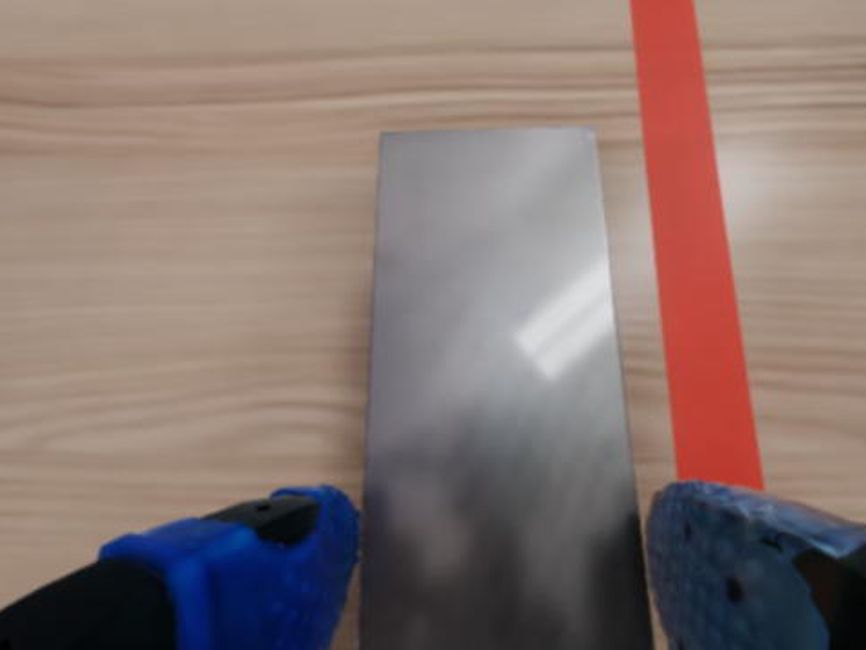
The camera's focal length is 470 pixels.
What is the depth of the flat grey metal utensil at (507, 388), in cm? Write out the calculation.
Physical span ≈ 4.3 cm
Opposite edges: (368, 388), (623, 388)
Apparent span = 623 - 368 = 255 px
Depth = focal length * physical span / apparent span = 470 * 4.3 / 255 = 7.9 cm
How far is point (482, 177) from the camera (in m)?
0.092
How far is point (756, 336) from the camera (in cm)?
12.1
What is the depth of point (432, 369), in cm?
8.1
